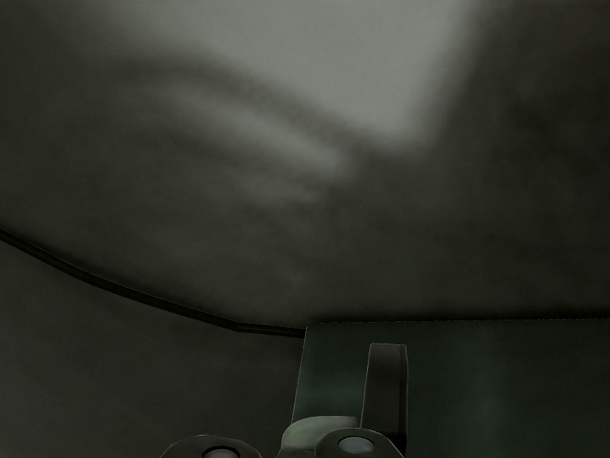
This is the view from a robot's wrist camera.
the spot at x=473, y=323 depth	23.1 cm.
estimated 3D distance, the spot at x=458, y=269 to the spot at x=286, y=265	4.7 cm.
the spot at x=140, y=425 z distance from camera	28.7 cm.
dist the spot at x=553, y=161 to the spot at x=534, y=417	6.4 cm.
